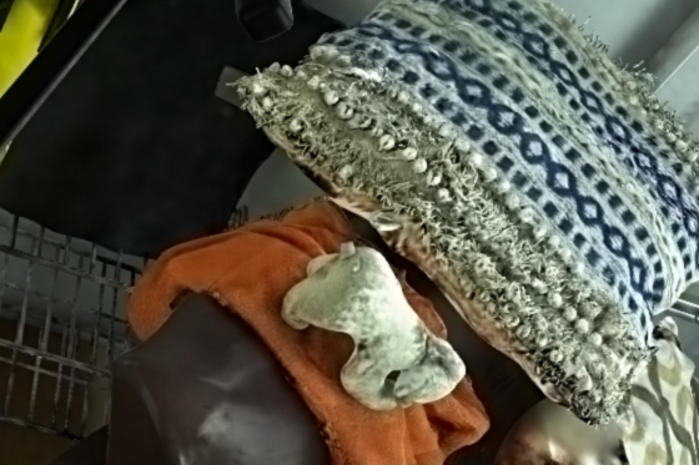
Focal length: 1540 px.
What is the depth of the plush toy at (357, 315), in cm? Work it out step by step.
Real size ≈ 17.3 cm
Endpoints: (310, 261), (431, 401)
Apparent size = √((431 − 310)² + (401 − 261)²) = 185 px
Depth = focal length × real size ÷ apparent size = 1540 × 17.3 ÷ 185 = 144.0 cm
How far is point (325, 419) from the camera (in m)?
1.43
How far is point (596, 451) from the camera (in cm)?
158.7
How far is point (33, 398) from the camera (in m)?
2.26
